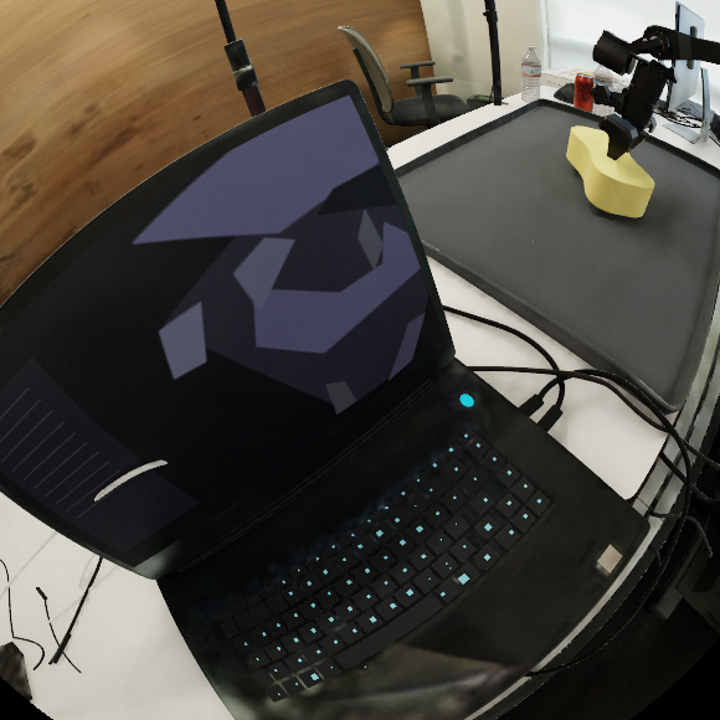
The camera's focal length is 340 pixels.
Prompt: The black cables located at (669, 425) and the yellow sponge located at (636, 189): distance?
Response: 0.372 m

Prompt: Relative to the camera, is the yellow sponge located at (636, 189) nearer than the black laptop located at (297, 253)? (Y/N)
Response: N

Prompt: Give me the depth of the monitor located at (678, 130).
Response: 0.568 m

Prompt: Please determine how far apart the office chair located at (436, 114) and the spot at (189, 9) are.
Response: 1.477 m

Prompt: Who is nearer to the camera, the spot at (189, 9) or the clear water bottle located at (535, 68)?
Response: the clear water bottle located at (535, 68)

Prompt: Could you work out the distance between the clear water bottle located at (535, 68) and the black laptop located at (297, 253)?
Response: 1.074 m

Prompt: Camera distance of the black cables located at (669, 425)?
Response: 0.256 m

